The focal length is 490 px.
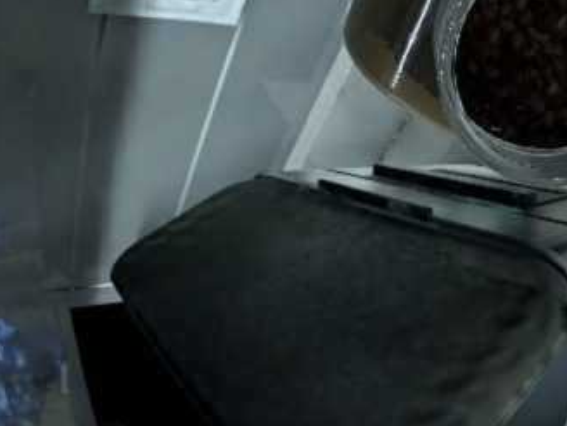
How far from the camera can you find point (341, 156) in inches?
18.90

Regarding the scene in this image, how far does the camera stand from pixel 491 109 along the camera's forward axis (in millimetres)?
278

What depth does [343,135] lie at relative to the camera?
1.494ft

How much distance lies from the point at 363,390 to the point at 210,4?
10.49 inches

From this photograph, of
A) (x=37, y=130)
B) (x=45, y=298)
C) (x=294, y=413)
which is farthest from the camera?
(x=45, y=298)

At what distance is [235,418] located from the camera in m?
0.146

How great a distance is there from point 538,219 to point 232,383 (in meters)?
0.146

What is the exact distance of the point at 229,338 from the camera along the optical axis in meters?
0.183

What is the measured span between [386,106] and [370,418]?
36.5cm

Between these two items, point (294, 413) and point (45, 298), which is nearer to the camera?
point (294, 413)

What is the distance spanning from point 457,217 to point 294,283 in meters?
0.072

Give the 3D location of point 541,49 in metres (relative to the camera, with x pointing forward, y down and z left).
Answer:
(0.251, -0.093, -0.155)

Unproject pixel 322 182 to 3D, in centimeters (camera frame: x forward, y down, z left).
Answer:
(25.5, -1.6, -2.0)

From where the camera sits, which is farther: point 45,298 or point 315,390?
point 45,298

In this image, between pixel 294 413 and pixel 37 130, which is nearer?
pixel 294 413

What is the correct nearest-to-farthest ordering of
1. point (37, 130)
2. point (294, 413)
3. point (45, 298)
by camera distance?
point (294, 413) → point (37, 130) → point (45, 298)

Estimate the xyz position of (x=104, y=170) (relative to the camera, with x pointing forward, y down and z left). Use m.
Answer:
(0.390, -0.033, 0.150)

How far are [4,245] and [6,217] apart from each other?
0.131ft

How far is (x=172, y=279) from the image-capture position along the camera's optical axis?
238 mm

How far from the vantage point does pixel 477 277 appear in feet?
0.521

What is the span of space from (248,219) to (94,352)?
0.607 feet

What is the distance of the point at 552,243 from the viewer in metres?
0.157

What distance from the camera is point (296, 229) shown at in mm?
236
